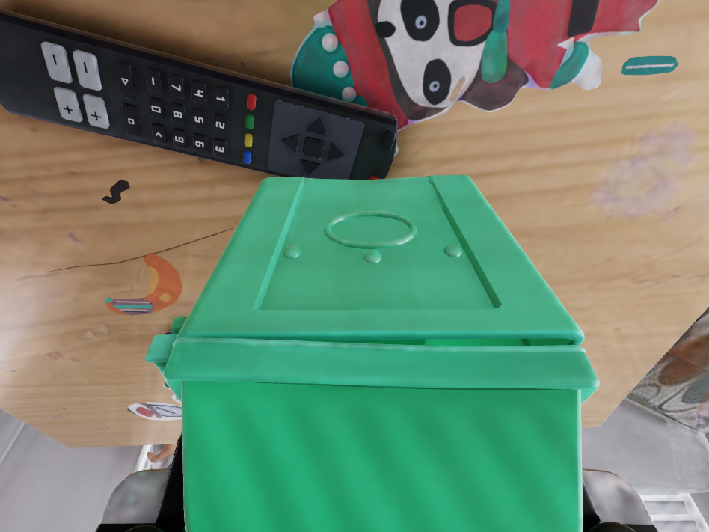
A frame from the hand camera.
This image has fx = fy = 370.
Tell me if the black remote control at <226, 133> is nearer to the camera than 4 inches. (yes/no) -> no
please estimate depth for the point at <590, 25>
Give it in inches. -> 5.4 inches
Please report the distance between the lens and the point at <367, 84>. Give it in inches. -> 5.9 inches
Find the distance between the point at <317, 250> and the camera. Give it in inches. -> 3.5 inches
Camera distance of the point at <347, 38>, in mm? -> 138 millimetres
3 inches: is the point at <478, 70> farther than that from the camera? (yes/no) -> yes
